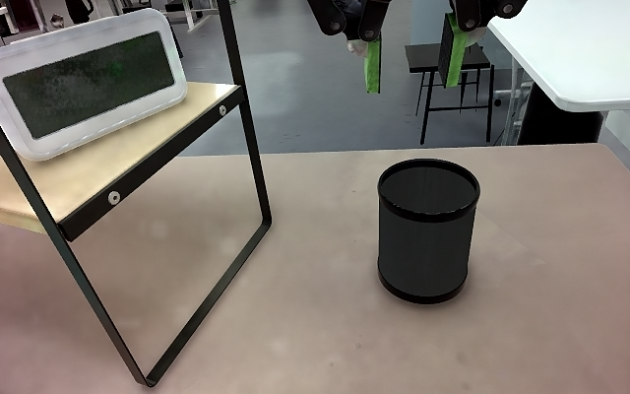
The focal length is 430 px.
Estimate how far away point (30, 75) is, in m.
0.274
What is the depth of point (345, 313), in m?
0.370
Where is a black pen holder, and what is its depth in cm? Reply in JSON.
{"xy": [433, 215], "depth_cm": 31.3}
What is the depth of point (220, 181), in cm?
55.7
